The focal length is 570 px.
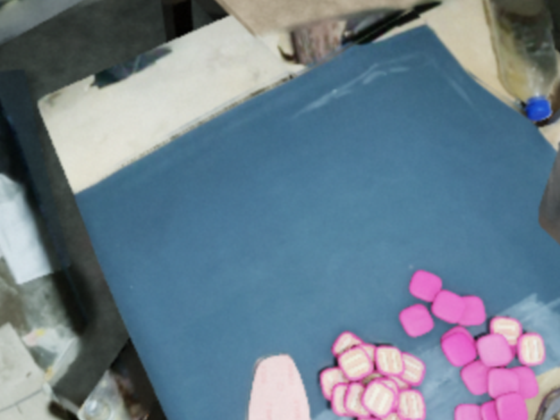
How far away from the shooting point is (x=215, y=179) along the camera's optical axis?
33.43 inches

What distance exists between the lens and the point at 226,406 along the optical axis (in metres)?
0.726

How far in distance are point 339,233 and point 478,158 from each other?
0.808ft

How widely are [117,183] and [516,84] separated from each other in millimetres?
632

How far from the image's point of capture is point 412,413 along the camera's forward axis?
0.727 m

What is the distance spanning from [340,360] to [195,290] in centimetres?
21.6

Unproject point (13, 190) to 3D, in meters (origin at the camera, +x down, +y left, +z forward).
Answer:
(-0.048, 0.652, 1.329)

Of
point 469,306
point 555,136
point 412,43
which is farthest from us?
point 412,43

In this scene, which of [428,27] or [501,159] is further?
[428,27]

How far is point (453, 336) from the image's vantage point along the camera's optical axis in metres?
0.769

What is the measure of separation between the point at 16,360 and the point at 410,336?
859mm

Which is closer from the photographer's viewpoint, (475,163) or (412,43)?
(475,163)

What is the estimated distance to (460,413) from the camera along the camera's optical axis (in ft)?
2.436

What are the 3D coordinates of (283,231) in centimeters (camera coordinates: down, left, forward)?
(3.1, -0.3, 82.6)

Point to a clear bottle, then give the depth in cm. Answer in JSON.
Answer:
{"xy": [521, 38], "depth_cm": 90.8}

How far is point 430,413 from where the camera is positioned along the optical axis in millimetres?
747

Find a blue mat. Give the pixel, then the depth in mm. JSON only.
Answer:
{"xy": [296, 256], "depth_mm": 814}

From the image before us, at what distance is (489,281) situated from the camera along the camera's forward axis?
809 millimetres

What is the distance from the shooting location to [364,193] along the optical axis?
2.796 ft
